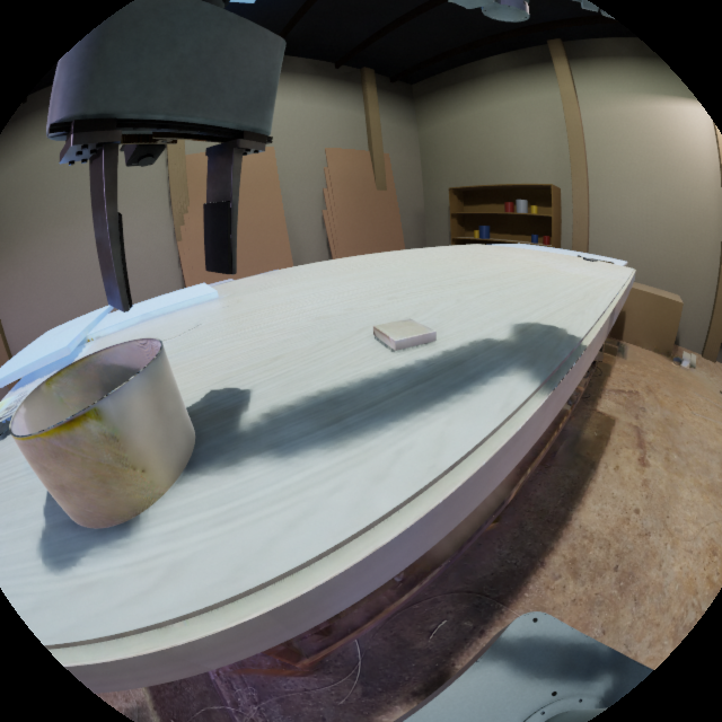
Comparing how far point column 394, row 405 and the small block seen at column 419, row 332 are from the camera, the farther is the small block seen at column 419, row 332.
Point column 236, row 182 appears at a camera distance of 15.7 centimetres.
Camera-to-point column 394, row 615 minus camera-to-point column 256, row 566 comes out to 61.6 centimetres.
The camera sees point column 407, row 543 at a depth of 11.6 centimetres.
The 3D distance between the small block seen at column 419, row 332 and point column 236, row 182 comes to 19.8 centimetres.
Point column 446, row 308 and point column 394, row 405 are 23.0 centimetres apart.
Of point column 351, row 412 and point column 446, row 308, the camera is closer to point column 351, row 412.
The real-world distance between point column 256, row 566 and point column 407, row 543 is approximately 6.7 centimetres.
